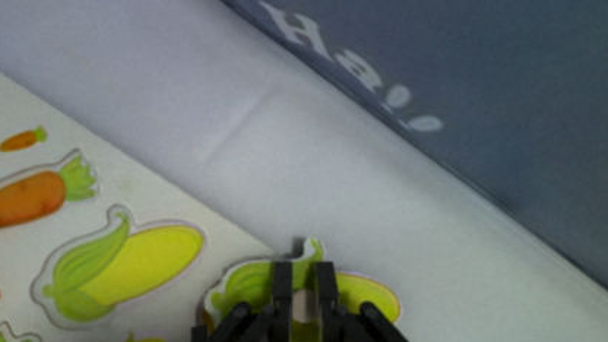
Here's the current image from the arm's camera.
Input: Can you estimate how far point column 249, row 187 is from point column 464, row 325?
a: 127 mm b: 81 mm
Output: a: 127 mm
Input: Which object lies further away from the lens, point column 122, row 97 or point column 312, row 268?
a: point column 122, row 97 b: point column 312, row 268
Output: a: point column 122, row 97
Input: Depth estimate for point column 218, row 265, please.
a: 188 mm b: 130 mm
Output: a: 188 mm
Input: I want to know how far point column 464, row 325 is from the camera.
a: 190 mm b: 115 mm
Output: a: 190 mm
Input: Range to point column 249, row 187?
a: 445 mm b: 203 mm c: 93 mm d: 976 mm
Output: b: 203 mm
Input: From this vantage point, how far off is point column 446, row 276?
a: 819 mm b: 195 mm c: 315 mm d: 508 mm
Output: b: 195 mm
